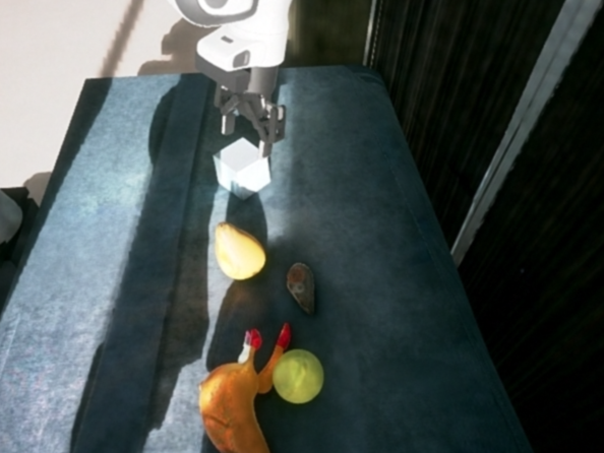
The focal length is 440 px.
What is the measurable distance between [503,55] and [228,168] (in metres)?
0.49

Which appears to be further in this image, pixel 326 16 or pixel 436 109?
pixel 326 16

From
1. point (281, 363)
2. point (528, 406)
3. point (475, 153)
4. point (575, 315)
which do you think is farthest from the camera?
point (475, 153)

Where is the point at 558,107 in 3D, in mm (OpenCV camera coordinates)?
(365, -170, 636)

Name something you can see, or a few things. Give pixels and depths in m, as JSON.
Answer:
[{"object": "yellow pear", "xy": [246, 253], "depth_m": 0.671}, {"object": "yellow green ball", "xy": [291, 380], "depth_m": 0.544}, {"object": "orange rubber chicken", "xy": [221, 419], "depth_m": 0.510}, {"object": "white cube", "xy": [238, 171], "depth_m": 0.763}]

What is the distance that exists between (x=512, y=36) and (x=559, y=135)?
0.577 ft

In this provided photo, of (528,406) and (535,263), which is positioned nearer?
(535,263)

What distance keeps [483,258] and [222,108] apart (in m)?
0.57

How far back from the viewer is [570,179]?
62.3 centimetres

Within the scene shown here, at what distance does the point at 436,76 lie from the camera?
0.89 meters

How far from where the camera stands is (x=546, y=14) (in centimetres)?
62.1

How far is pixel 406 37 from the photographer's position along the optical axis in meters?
0.96

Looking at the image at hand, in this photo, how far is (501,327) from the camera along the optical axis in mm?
829

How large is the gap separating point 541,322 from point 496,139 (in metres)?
0.31

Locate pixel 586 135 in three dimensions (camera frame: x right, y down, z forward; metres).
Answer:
(0.374, -0.120, 0.589)

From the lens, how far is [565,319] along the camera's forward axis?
2.142ft

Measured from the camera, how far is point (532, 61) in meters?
0.67

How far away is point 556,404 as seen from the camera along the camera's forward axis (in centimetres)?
68.6
